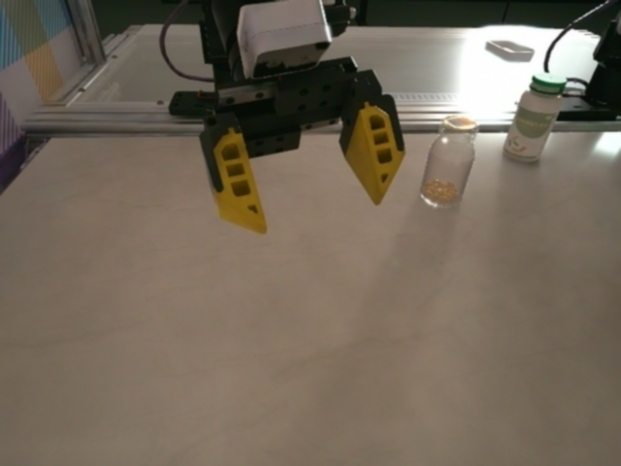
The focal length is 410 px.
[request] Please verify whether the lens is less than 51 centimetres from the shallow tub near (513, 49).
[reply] No
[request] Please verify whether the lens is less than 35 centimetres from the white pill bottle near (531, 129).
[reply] No
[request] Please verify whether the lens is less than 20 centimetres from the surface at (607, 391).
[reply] No
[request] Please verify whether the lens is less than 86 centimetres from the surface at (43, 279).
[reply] Yes
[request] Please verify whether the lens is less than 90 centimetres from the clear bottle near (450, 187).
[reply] Yes
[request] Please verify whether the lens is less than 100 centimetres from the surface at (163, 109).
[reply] Yes
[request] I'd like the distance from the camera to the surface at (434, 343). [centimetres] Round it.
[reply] 33
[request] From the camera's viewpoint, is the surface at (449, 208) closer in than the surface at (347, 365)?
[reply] No
